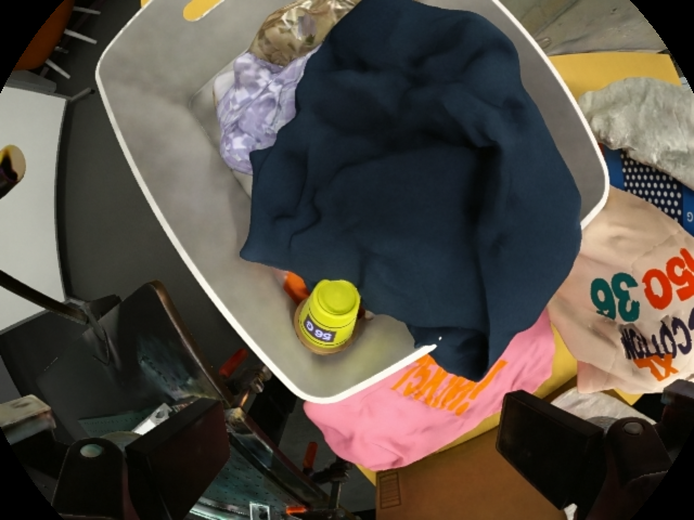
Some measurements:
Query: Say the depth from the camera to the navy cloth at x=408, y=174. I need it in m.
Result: 0.130
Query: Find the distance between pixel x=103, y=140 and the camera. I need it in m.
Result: 1.008
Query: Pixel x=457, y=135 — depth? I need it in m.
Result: 0.110
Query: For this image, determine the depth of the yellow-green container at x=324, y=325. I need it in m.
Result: 0.180
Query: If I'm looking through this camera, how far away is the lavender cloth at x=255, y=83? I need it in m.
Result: 0.185
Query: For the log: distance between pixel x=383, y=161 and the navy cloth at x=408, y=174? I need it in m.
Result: 0.015
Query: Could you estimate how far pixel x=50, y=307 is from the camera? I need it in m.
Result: 0.188
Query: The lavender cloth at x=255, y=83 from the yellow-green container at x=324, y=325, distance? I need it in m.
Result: 0.208
